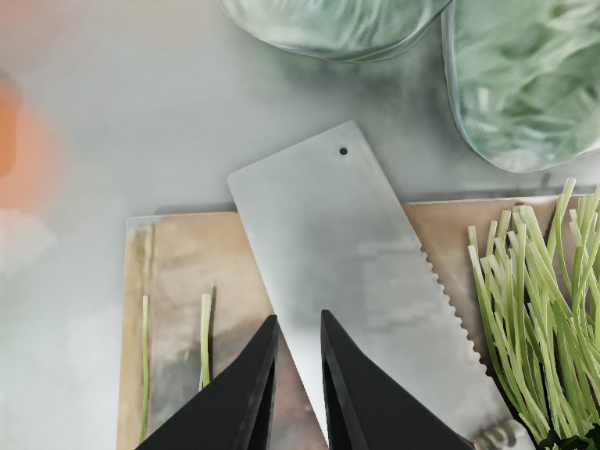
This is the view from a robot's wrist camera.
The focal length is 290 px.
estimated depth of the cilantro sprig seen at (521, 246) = 16.7 cm.
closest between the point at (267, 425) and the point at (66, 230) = The point at (267, 425).
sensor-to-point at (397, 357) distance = 16.5 cm.
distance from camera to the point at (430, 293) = 17.2 cm.
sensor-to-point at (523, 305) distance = 16.1 cm.
